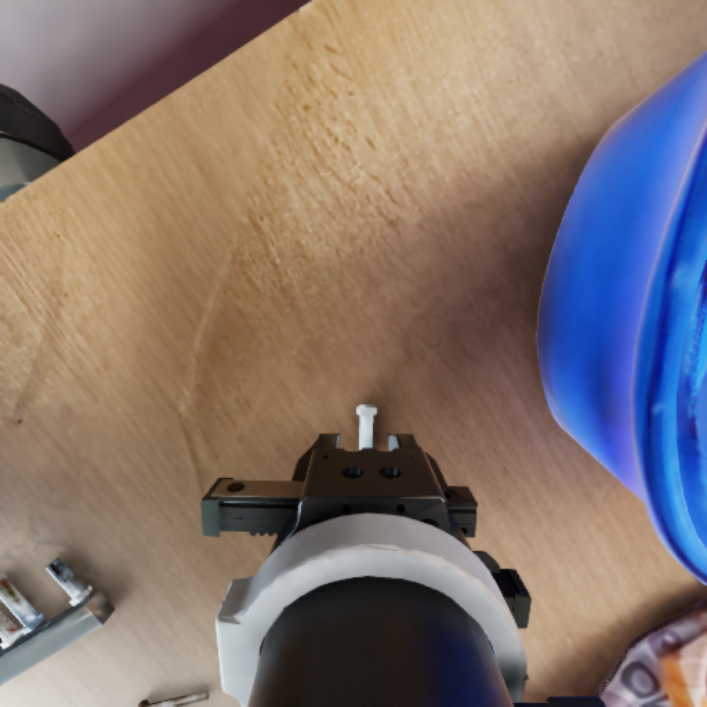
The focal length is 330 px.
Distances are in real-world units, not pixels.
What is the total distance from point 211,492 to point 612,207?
0.554 feet

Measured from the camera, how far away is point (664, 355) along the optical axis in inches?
3.40

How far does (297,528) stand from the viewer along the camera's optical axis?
8.1 cm

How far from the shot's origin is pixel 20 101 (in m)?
0.262

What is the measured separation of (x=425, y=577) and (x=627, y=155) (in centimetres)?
15.9

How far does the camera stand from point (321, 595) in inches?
2.51

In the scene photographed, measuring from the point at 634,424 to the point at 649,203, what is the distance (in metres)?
0.069

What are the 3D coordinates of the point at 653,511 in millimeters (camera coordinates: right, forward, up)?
(89, 99, -47)

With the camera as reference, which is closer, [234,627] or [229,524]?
[234,627]

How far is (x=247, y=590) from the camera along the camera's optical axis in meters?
0.074

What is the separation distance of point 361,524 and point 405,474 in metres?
0.023

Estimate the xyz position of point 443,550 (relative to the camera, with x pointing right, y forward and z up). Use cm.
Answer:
(1.8, 6.7, -4.0)

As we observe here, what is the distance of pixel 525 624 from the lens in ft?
0.332

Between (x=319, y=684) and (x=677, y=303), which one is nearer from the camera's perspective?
(x=319, y=684)

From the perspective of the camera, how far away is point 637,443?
9.7 cm

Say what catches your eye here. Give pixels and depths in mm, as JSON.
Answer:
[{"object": "grey metal bar", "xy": [82, 617], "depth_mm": 209}]

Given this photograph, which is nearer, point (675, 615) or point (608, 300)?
point (608, 300)

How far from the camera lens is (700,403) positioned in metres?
0.188
